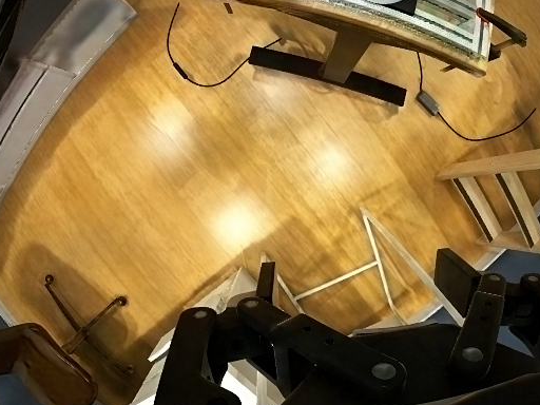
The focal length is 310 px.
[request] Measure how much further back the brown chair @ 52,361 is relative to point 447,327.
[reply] 90.2 cm, approximately.
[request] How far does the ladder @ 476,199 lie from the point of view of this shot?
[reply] Looks like 113.7 cm.
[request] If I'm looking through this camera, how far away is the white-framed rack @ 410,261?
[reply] Estimated at 72.6 cm.
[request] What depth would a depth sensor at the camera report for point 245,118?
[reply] Estimated at 125.8 cm.
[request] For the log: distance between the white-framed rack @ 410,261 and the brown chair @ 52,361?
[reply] It comes to 142.7 cm.
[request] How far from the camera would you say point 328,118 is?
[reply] Point 328,118 sits about 123.6 cm away.
